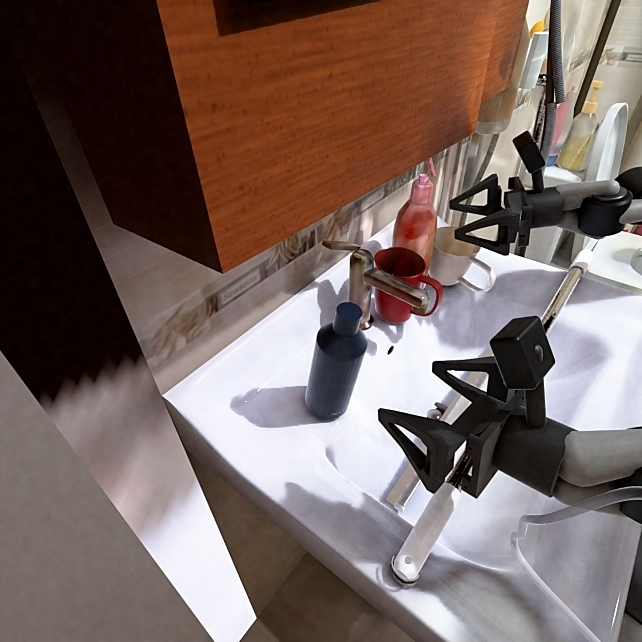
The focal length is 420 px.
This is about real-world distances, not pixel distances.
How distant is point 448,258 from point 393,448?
1.032ft

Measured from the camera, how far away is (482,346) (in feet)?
2.51

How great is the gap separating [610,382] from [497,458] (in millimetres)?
361

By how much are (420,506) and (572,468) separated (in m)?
0.31

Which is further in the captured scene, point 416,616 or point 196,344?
point 196,344

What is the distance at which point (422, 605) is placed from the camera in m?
0.37

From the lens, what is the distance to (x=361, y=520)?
17.10 inches

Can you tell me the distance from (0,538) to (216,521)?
362 millimetres

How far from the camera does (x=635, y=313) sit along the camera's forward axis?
67.1 centimetres

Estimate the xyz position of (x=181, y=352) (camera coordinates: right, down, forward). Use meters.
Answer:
(-0.160, 0.037, 0.490)

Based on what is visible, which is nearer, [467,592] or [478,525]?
[467,592]

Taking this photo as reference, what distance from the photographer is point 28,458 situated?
387 millimetres

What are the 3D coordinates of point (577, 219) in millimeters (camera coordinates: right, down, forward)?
(364, -144, 603)

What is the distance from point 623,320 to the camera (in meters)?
0.67

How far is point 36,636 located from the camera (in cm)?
48.2

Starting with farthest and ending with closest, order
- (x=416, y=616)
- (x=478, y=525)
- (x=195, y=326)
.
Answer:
1. (x=478, y=525)
2. (x=195, y=326)
3. (x=416, y=616)

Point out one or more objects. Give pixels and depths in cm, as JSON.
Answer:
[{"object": "pole", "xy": [404, 568], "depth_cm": 37.1}, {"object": "brownish metal tap", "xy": [364, 281], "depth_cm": 60.4}, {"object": "dark blue bottle", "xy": [326, 384], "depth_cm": 49.2}, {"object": "white cord", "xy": [589, 636], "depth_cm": 33.7}, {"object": "yellow pump bottle", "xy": [577, 152], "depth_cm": 126.1}]

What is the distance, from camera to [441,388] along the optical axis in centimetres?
73.0
